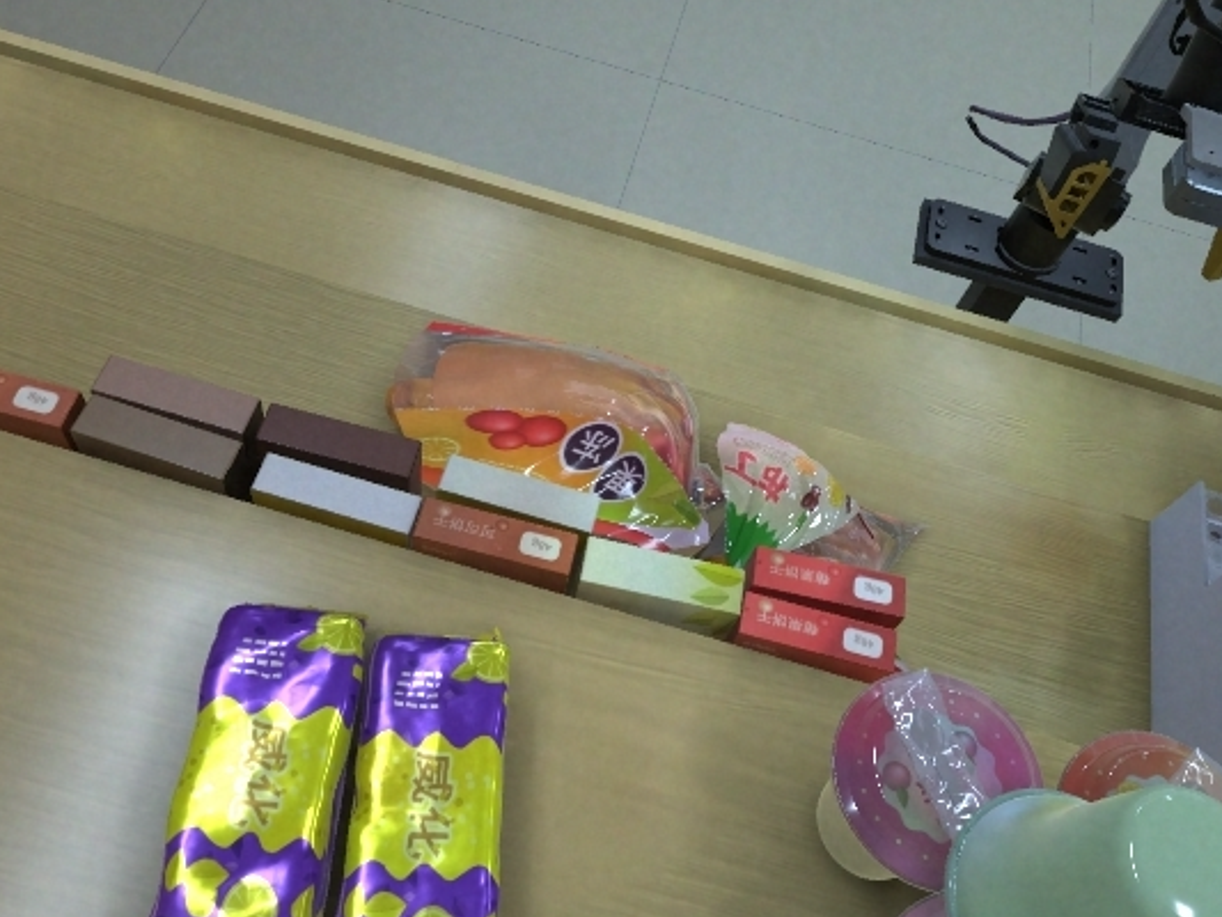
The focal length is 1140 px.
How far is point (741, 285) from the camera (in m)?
1.070
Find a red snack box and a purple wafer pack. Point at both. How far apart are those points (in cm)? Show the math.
Red snack box: at (776, 636), depth ≈ 55.7 cm
Purple wafer pack: at (287, 730), depth ≈ 46.6 cm
Difference across the image ≈ 21.4 cm
Depth difference = 55.7 - 46.6 = 9.1 cm
Straight-line distance = √(difference across the image² + depth difference²) = √(21.4² + 9.1²) = 23.3 cm
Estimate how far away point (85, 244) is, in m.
0.811
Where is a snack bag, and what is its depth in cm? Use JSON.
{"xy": [799, 510], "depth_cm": 69.8}
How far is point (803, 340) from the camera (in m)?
1.048
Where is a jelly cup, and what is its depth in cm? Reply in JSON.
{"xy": [1175, 895], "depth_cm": 34.2}
